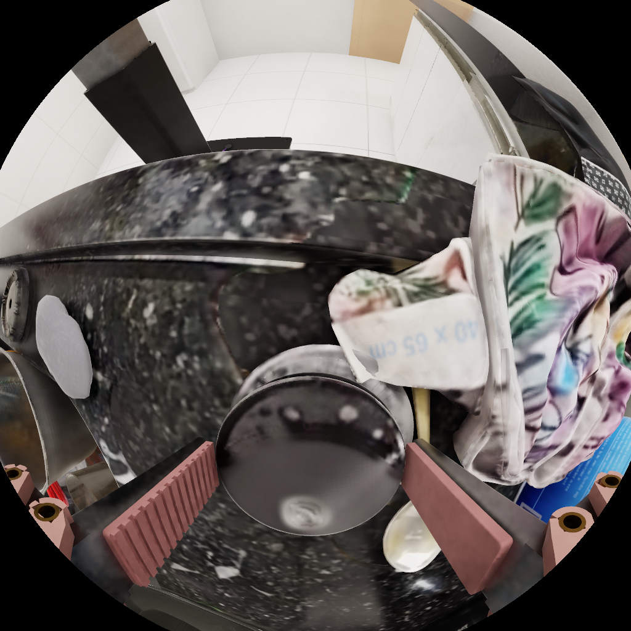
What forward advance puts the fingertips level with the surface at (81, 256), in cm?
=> 1.6
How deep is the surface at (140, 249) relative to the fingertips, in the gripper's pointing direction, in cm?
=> 0.7
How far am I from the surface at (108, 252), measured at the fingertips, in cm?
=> 15.4
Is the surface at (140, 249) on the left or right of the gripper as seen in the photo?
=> left
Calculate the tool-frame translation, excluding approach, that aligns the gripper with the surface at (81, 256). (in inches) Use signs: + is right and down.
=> (-6.4, -3.9)
